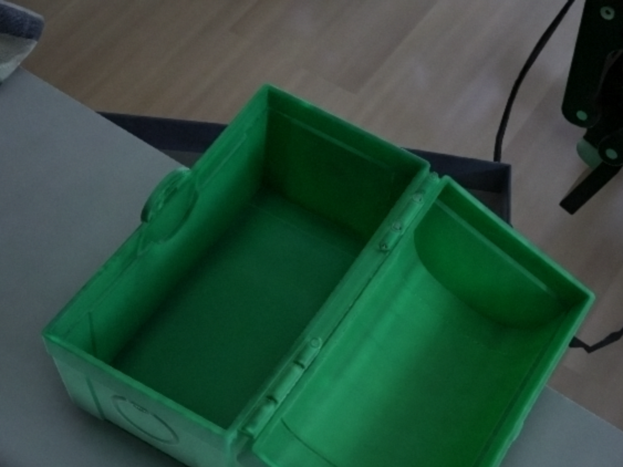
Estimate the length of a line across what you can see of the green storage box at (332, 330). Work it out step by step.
Physical span ≈ 15.7 cm
Edges: (140, 219), (516, 436)
Span in pixels = √((516 − 140)² + (436 − 219)²) = 434 px
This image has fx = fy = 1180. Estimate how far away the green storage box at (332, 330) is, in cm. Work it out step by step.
Depth = focal length × physical span ÷ span in pixels = 1180 × 15.7 ÷ 434 = 42.7 cm
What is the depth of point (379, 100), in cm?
136.2
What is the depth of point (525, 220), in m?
1.273
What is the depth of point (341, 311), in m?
0.409
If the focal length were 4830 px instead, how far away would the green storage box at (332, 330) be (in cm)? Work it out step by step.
Depth = focal length × physical span ÷ span in pixels = 4830 × 15.7 ÷ 434 = 174.7 cm
